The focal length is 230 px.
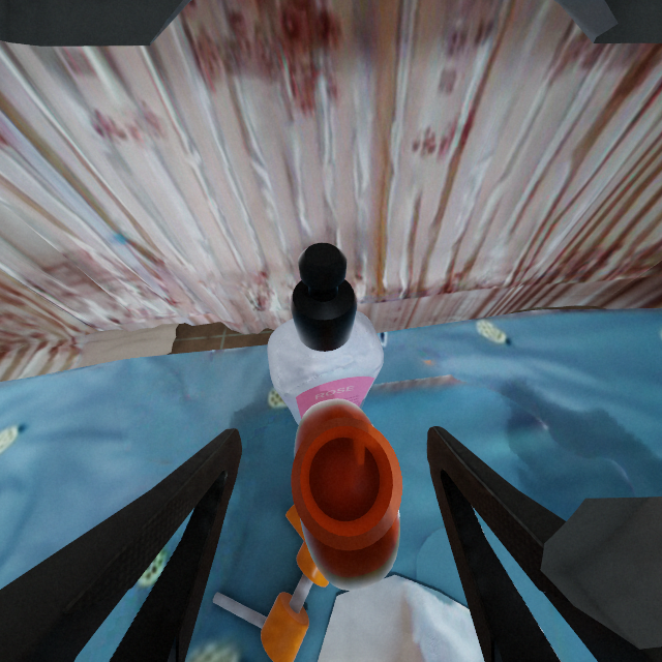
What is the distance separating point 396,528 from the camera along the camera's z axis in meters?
0.063

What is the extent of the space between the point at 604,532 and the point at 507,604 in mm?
94

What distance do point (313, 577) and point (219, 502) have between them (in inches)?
6.42

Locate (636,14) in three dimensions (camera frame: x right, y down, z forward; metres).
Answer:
(0.014, -0.014, 0.010)

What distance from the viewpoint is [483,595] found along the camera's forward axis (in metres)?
0.065

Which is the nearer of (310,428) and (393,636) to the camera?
(310,428)

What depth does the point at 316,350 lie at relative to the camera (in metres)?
0.124

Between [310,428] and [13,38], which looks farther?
[310,428]

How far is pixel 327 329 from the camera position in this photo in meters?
0.105

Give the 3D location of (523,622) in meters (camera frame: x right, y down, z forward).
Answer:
(0.053, 0.079, 0.062)

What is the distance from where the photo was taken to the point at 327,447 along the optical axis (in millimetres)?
68

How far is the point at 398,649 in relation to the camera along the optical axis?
6.81 inches

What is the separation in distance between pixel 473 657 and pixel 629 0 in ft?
1.046

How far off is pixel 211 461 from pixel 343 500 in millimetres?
45

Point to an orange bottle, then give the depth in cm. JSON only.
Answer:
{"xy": [342, 505], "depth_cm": 6.0}

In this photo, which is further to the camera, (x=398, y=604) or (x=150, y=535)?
(x=398, y=604)

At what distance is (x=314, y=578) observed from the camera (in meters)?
0.175

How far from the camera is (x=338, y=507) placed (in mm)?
60
